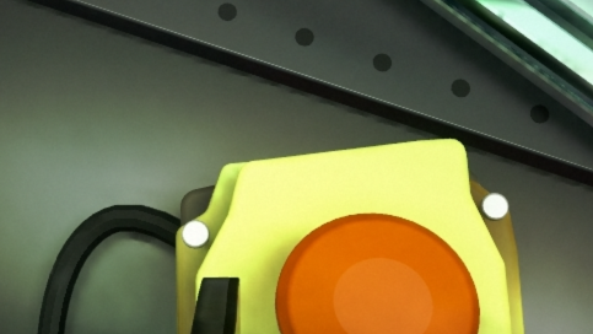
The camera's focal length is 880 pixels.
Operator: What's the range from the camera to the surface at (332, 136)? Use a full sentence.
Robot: From where the picture was taken, the surface at (332, 136) is about 0.281 m away.
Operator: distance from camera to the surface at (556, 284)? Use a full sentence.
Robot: The surface at (556, 284) sits 0.276 m from the camera.
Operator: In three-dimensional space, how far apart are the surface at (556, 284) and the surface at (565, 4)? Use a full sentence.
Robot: Measured in 3D, the distance from the surface at (556, 284) to the surface at (565, 4) is 0.085 m.
